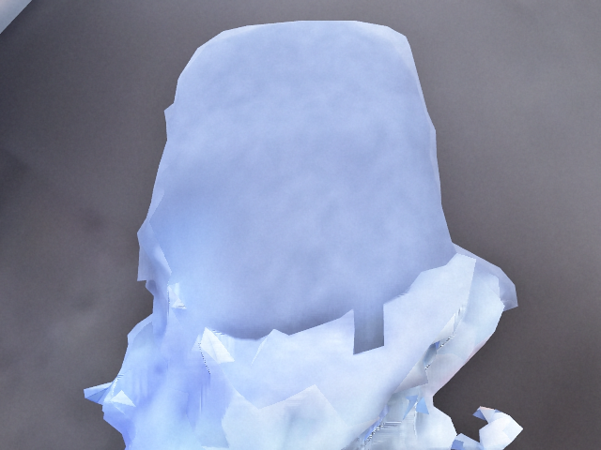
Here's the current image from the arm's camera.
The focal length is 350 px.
Operator: Let me know the depth of pixel <179, 284>. (Unit: centimeters) No need to be exact.
Robot: 8 cm
Operator: depth from camera for pixel <331, 94>
(Unit: centimeters) No need to be exact.
Robot: 8 cm
Operator: dist pixel <380, 110> to pixel <272, 447> in centimeters? No need to be exact.
Robot: 7 cm
Operator: Distance between pixel <179, 284> and pixel <337, 300> please
(Unit: centimeters) No need to be exact.
Robot: 4 cm
Operator: What's the z-distance of pixel <337, 300> from the camera in centimeters? No need to be exact.
Robot: 7 cm
